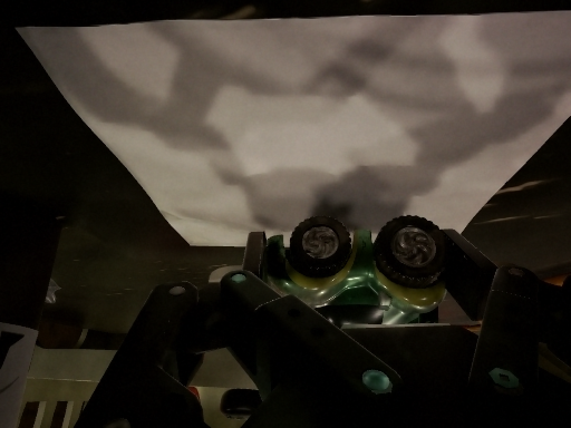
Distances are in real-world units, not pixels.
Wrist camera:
Input: How far would I have to move to get from the spot at column 270, row 166 to the spot at column 235, row 408 in a straight line?
Output: approximately 0.333 m
Input: Is the distance from the camera to the spot at column 138, row 177 smaller than the distance from the camera to the spot at column 419, row 132? True or false?
Output: false
Input: How far from the camera would you say the spot at column 448, row 404 is?
Output: approximately 0.076 m
Input: Which is closer to the camera if you compare the spot at column 524, row 402 and the spot at column 554, row 108?
Output: the spot at column 524, row 402
Input: What's the camera depth reading for the spot at column 235, row 408?
Output: approximately 0.397 m
